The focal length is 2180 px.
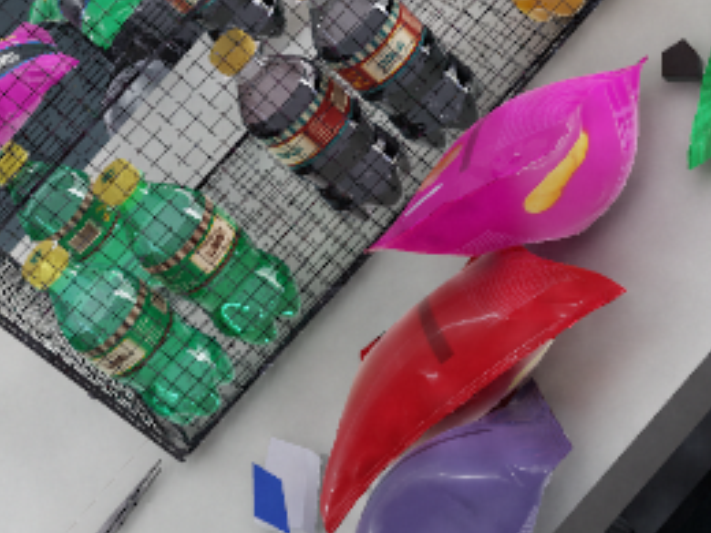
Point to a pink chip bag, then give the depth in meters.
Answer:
(567, 129), 1.154 meters

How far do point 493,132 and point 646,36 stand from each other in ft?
0.606

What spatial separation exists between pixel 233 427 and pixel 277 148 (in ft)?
0.590

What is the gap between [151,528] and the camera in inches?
54.77

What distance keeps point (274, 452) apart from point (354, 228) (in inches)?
7.53

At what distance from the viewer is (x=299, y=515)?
1.263m

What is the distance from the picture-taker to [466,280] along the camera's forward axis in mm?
1213

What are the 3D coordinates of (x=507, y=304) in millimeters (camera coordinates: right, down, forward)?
(81, 20, 1169)

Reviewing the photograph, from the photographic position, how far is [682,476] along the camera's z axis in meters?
2.167

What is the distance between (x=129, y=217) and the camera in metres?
1.330

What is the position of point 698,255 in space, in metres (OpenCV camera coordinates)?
(0.185, -0.006, 1.175)

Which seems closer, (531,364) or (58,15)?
(531,364)

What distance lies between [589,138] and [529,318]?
11.0 cm

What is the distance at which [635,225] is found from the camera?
1.231 meters

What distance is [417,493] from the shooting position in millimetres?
1089

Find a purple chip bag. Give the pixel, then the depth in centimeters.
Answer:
(474, 498), 107.1 centimeters

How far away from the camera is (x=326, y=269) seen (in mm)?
1438

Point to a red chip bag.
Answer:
[479, 315]
